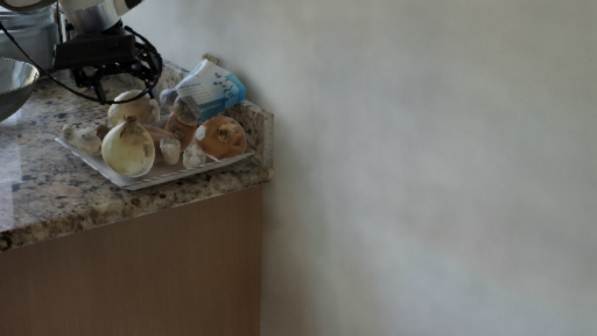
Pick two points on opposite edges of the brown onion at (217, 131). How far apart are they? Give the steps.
Real size: about 7.7 cm
Opposite edges: (214, 116), (225, 158)
Size in pixels = sqrt((225 - 214)^2 + (158 - 116)^2) = 43 px
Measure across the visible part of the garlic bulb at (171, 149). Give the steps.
Real size: about 4.9 cm
Opposite edges: (171, 136), (171, 164)
Size in pixels = 164 - 136 = 28 px
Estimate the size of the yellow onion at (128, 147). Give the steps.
Real size: about 9.3 cm
Opposite edges: (110, 129), (150, 169)
Size in pixels = sqrt((150 - 110)^2 + (169 - 129)^2) = 57 px
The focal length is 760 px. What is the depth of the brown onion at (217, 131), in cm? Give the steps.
Distance from the camera = focal length * real size / size in pixels = 760 * 7.7 / 43 = 136.1 cm
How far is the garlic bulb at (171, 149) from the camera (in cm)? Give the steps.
Distance from the camera = focal length * real size / size in pixels = 760 * 4.9 / 28 = 133.0 cm
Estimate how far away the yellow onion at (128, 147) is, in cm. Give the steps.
Distance from the camera = focal length * real size / size in pixels = 760 * 9.3 / 57 = 124.0 cm
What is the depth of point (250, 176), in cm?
136.4
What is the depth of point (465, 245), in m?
1.037
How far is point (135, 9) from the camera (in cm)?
172.8
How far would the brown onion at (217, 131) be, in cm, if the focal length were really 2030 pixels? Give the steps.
Distance from the camera = focal length * real size / size in pixels = 2030 * 7.7 / 43 = 363.5 cm
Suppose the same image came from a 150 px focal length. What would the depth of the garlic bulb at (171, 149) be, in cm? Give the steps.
Distance from the camera = focal length * real size / size in pixels = 150 * 4.9 / 28 = 26.2 cm
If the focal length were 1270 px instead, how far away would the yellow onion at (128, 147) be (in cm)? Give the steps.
Distance from the camera = focal length * real size / size in pixels = 1270 * 9.3 / 57 = 207.2 cm
